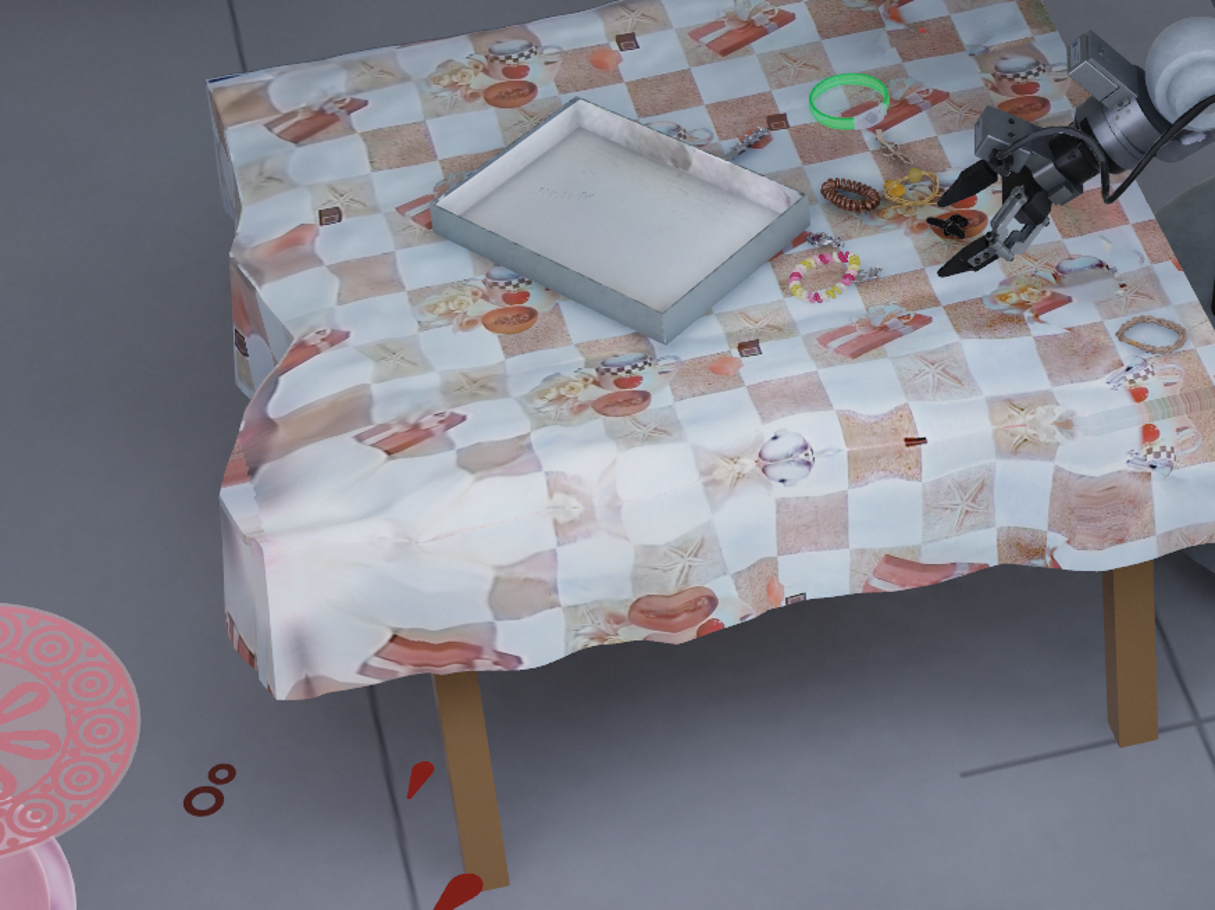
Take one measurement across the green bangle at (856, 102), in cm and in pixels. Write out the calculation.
Physical size ~ 7.9 cm
Edges: (809, 102), (889, 102)
Apparent size = 889 - 809 = 80 px
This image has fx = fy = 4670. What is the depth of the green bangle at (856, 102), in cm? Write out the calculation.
Distance = focal length * physical size / apparent size = 4670 * 7.9 / 80 = 461.2 cm
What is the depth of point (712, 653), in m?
4.789
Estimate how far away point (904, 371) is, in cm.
427.6
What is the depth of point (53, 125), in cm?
561.9
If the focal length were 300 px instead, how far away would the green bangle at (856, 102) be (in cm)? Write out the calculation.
Distance = focal length * physical size / apparent size = 300 * 7.9 / 80 = 29.6 cm
